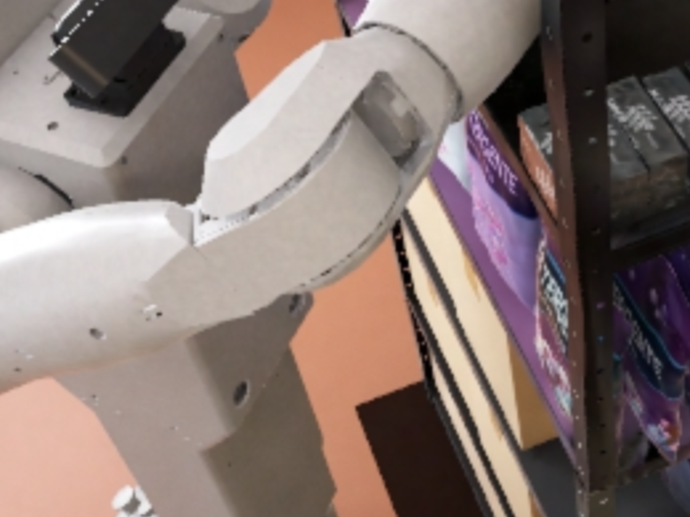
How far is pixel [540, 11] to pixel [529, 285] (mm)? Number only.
580

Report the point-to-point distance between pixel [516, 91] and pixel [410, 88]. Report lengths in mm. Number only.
376

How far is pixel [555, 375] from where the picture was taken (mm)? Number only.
1297

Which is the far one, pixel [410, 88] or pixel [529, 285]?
pixel [529, 285]

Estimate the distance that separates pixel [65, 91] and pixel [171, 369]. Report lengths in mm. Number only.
325

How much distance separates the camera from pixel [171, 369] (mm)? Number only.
1230

